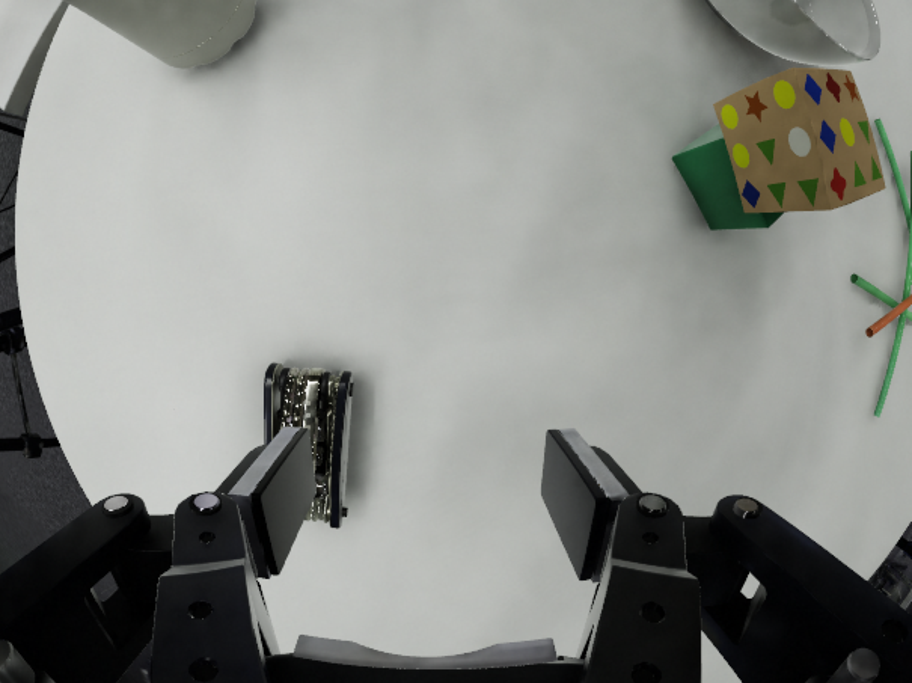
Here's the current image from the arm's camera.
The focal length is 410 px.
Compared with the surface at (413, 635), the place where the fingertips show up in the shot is higher.
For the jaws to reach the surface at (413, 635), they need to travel 1cm to the left, 21cm down and 10cm forward.
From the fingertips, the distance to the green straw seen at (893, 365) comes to 43cm.
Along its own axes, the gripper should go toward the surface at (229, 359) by 11cm to the left and 0cm up.
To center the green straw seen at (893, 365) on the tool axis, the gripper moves 42cm to the right and 1cm down.
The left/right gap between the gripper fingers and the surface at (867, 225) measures 36cm to the right.
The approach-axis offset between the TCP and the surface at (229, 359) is 10cm.
